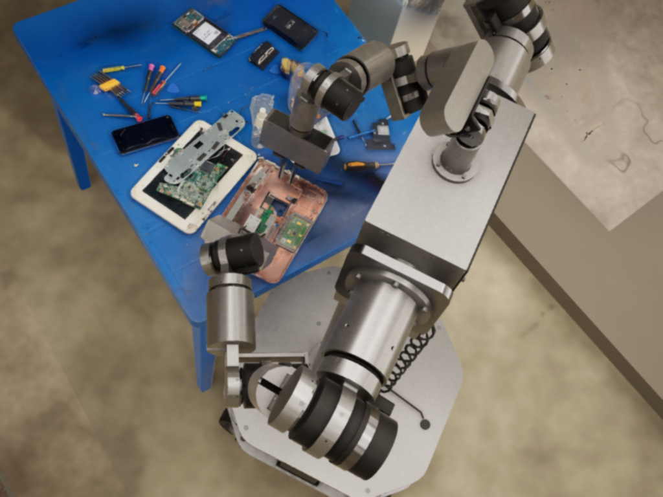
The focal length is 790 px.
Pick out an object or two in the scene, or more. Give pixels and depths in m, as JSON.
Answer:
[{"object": "grey metal bracket plate", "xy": [191, 156], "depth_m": 1.887}, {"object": "opened phone", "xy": [215, 41], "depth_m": 2.070}, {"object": "large green motherboard", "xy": [193, 189], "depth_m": 1.854}, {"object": "black phone", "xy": [136, 140], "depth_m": 1.897}, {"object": "yellow bit holder", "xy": [112, 85], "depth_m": 1.951}]

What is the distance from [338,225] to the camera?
1891 mm

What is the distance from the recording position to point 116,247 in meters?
2.611

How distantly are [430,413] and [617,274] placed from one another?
3.383 ft

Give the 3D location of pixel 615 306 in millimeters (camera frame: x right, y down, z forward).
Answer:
(975, 199, 2705)

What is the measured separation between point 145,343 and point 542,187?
1.505 m

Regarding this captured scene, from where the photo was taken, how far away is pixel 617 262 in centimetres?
278.3

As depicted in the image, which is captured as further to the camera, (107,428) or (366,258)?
(107,428)

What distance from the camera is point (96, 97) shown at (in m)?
1.946

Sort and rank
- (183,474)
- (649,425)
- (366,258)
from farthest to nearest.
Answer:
(649,425), (183,474), (366,258)

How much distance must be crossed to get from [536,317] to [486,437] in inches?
18.71

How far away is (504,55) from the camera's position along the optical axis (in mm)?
1360

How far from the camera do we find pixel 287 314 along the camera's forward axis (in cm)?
219.5

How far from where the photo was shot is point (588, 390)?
264.1cm

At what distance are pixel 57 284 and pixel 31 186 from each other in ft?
1.242

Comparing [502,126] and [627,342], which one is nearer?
[502,126]

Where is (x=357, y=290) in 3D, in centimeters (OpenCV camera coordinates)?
(3.8, 6.1, 115.6)

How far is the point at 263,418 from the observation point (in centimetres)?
205.9
